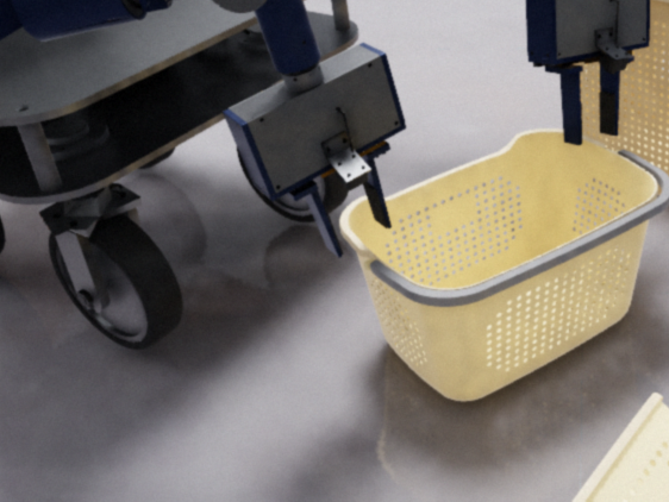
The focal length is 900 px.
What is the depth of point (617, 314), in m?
1.06
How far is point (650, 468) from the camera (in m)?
0.74
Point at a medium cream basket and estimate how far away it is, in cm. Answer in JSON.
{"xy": [499, 305], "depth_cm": 90.6}
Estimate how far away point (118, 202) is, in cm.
99.6
